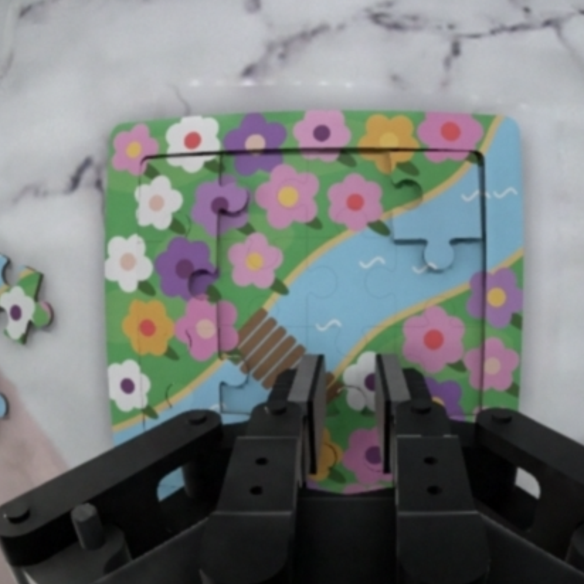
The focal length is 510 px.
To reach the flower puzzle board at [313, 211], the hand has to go left.
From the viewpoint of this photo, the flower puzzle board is 6.7 inches away.
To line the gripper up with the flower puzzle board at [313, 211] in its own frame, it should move 0.5 inches to the left and 2.1 inches up.
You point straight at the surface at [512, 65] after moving 2.4 inches to the right and 4.3 inches up.
